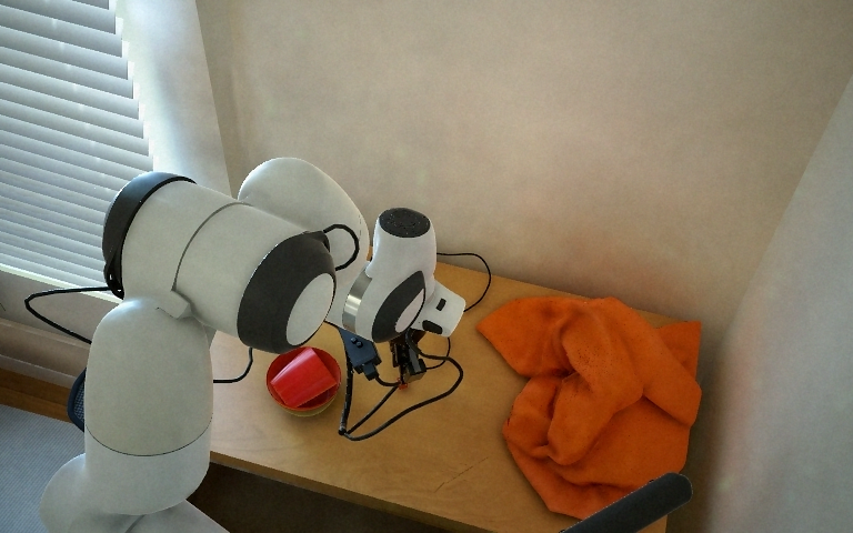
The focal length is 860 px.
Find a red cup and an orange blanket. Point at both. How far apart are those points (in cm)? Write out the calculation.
Red cup: pixel (297, 383), depth ~ 133.3 cm
Orange blanket: pixel (592, 449), depth ~ 127.4 cm
Offset in the image plane ~ 45.6 cm
Depth offset = 133.3 - 127.4 = 5.9 cm
Distance = sqrt(offset in the image plane**2 + depth offset**2) = sqrt(45.6**2 + 5.9**2) = 46.0 cm
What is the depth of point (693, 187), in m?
1.360
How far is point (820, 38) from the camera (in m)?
1.126
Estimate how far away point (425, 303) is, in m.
1.215
